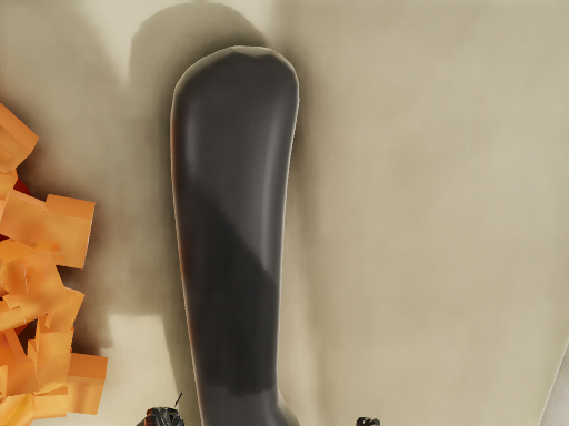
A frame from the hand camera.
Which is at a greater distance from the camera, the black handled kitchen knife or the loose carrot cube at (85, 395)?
The loose carrot cube.
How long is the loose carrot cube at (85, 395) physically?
Approx. 1.0 cm.
